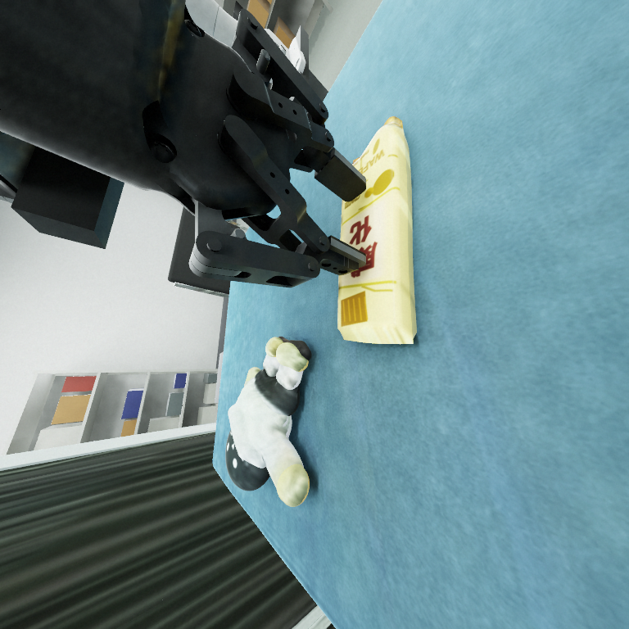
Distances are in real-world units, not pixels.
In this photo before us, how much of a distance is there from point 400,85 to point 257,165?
0.681ft

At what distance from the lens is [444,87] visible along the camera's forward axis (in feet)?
0.478

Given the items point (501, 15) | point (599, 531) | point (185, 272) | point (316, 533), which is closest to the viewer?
point (599, 531)

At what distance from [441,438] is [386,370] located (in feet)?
0.162

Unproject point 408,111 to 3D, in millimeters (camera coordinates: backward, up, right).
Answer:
(-169, 178, 83)

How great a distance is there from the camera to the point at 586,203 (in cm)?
8.5

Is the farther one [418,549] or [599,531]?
[418,549]

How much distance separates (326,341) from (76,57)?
0.197 m

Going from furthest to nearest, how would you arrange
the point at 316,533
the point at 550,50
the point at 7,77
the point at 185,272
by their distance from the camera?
the point at 185,272 → the point at 316,533 → the point at 550,50 → the point at 7,77

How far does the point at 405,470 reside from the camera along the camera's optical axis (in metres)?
0.124

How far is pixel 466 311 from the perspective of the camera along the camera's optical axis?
4.42 inches

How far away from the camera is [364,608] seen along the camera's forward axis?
0.131 m

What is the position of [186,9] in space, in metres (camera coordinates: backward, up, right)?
(-0.079, 0.125, -0.053)

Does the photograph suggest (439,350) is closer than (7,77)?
No

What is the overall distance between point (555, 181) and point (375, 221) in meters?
0.089

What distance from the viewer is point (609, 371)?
0.074 metres

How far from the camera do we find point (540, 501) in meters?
0.081

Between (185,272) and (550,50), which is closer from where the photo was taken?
(550,50)

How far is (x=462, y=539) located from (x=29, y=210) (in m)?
0.263

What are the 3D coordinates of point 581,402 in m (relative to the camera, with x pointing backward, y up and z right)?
(-0.078, -0.036, 0.108)

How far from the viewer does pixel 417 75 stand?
0.167 metres

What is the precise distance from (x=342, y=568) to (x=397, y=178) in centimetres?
29.9

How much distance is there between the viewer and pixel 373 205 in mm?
152
